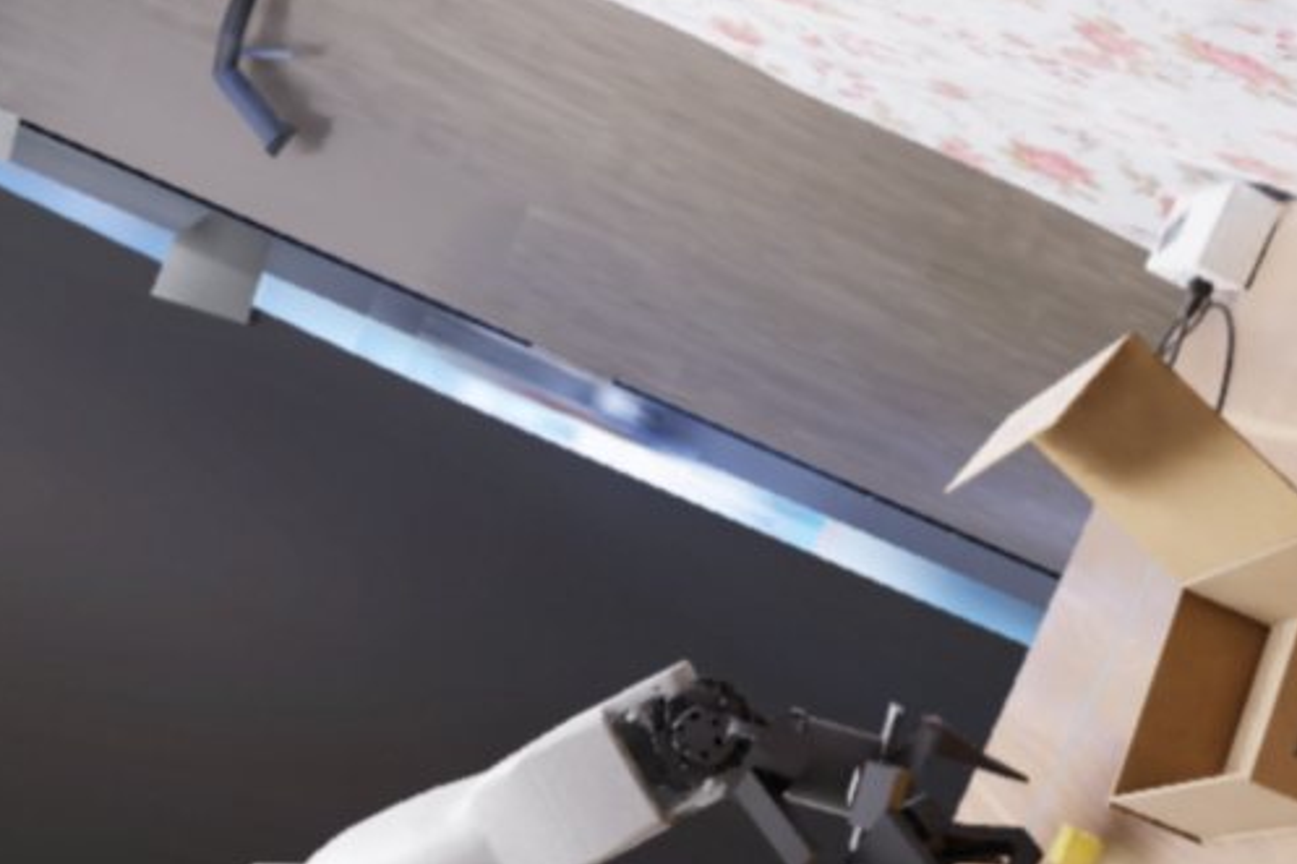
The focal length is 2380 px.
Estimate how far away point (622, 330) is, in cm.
303.9
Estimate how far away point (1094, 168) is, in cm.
197.8
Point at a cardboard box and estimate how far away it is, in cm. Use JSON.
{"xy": [1240, 747], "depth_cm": 144.1}
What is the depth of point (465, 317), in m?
3.044
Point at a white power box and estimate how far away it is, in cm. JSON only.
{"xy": [1233, 225], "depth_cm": 178.9}
